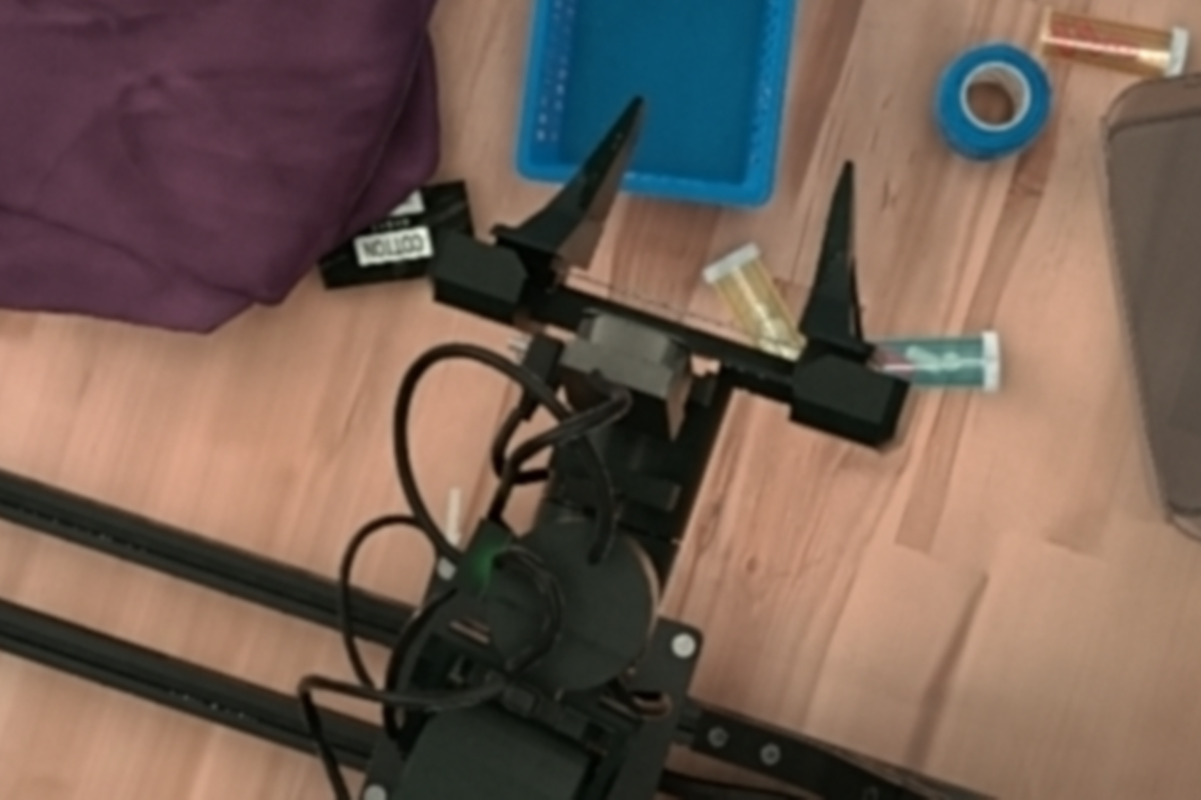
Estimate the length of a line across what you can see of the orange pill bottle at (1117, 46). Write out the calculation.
True span ~ 5.7 cm
Opposite edges: (1040, 31), (1168, 57)
Span in pixels = sqrt((1168 - 1040)**2 + (57 - 31)**2) = 131 px
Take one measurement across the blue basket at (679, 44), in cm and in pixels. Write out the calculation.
True span ~ 11.2 cm
Opposite edges: (536, 2), (793, 33)
Span in pixels = sqrt((793 - 536)**2 + (33 - 2)**2) = 259 px
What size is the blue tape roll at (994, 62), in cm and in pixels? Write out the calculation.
True span ~ 5.6 cm
Opposite edges: (948, 146), (1033, 61)
Span in pixels = sqrt((1033 - 948)**2 + (146 - 61)**2) = 120 px
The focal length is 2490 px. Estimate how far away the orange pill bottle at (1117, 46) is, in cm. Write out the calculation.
Depth = focal length * true span / span in pixels = 2490 * 5.7 / 131 = 108.3 cm
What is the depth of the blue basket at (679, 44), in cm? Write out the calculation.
Depth = focal length * true span / span in pixels = 2490 * 11.2 / 259 = 107.7 cm
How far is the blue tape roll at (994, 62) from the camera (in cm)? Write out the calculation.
Depth = focal length * true span / span in pixels = 2490 * 5.6 / 120 = 116.2 cm
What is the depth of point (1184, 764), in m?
1.104
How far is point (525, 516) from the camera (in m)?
1.129
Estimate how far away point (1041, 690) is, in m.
1.110
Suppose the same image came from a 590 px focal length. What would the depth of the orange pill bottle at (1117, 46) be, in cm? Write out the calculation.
Depth = focal length * true span / span in pixels = 590 * 5.7 / 131 = 25.7 cm
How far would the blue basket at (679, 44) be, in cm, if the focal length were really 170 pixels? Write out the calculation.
Depth = focal length * true span / span in pixels = 170 * 11.2 / 259 = 7.4 cm
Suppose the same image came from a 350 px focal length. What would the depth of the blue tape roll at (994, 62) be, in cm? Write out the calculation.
Depth = focal length * true span / span in pixels = 350 * 5.6 / 120 = 16.3 cm
